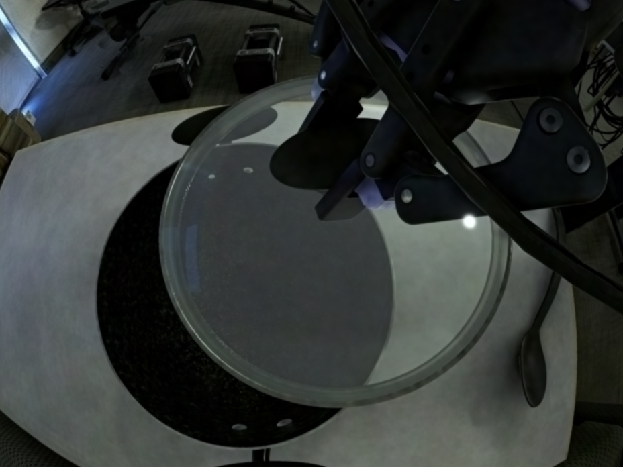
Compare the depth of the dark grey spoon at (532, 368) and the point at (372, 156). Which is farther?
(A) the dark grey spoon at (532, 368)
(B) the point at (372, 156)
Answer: A
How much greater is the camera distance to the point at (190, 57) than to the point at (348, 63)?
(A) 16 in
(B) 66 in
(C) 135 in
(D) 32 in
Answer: D
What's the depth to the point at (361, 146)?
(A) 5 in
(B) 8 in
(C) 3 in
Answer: A
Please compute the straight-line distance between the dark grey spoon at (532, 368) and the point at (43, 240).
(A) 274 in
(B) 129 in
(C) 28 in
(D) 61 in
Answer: C
